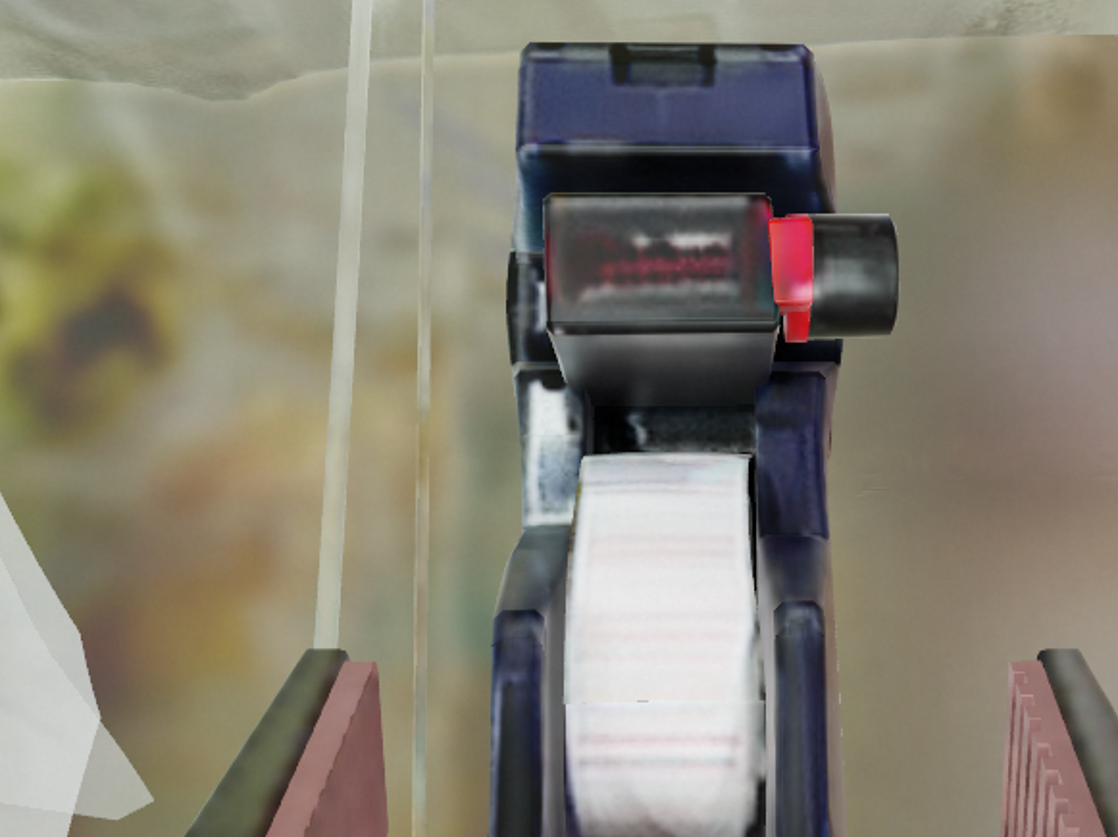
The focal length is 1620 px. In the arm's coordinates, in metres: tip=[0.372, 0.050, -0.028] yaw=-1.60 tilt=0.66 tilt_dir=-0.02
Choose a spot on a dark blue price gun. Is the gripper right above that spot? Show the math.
Dark blue price gun: pixel (676, 177)
Going straight down, the gripper lands at: (698, 739)
Offset right in the picture: about -0.004 m
Offset up in the picture: about 0.080 m
Picture right, in the arm's axes = (cos(yaw), sin(yaw)) = (cos(-1.60), sin(-1.60)) = (-0.029, -1.000)
Picture up, in the arm's axes = (-sin(yaw), cos(yaw)) = (1.000, -0.029)
Move = offset right * picture right + offset up * picture up = -0.004 * (-0.029, -1.000) + 0.080 * (1.000, -0.029) = (0.080, 0.002) m
New position = tip + move = (0.372, 0.050) + (0.080, 0.002) = (0.452, 0.052) m
Distance to move = sqrt(0.080^2 + 0.002^2) = 0.080 m
Lined up (within 0.02 m)? 0.080 >= 0.02, so no
